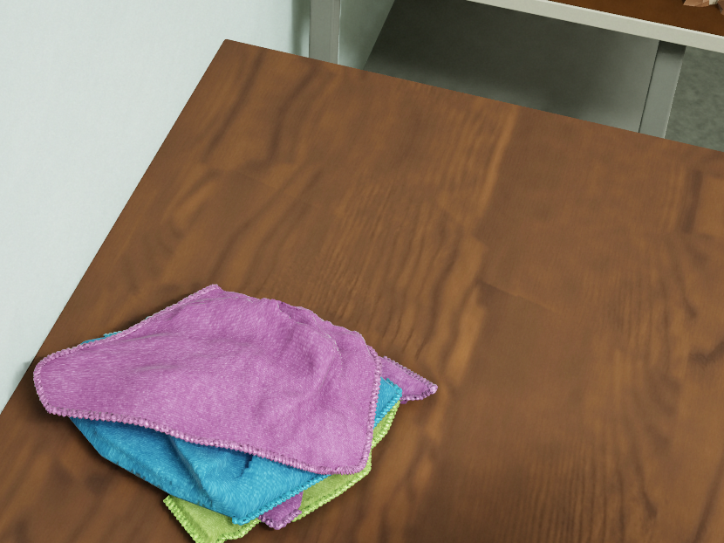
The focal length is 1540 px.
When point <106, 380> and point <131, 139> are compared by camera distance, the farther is point <131, 139>.
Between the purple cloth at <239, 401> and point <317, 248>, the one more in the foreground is the purple cloth at <239, 401>.
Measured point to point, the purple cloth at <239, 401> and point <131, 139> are 0.33 metres apart.
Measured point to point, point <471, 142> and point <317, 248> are 0.21 metres apart.
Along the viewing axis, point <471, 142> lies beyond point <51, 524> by 0.33 metres.
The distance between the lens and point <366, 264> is 1.39 metres.
